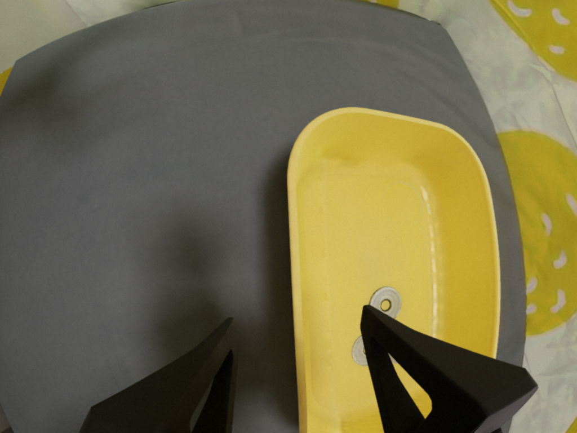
**Is the point at (473, 157) on the left or right of the gripper as seen in the photo? Return JSON.**
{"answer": "right"}

**I need the approach-axis distance from the fingertips to the point at (475, 266). Answer in m. Return JSON.**
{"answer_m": 0.056}

**What is the distance between the camera and the point at (473, 157)? Answer in m. Return JSON.**
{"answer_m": 0.162}

**The gripper should point straight at the point at (366, 181). How far must it move in each in-plane direction? Answer in m. Return JSON. Use signs: + is right and down.**
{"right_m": 0.066, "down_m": -0.039}

**What's the forward offset of the point at (366, 181) from the fingertips along the tool axis? Answer in m. Return JSON.**
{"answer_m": 0.122}

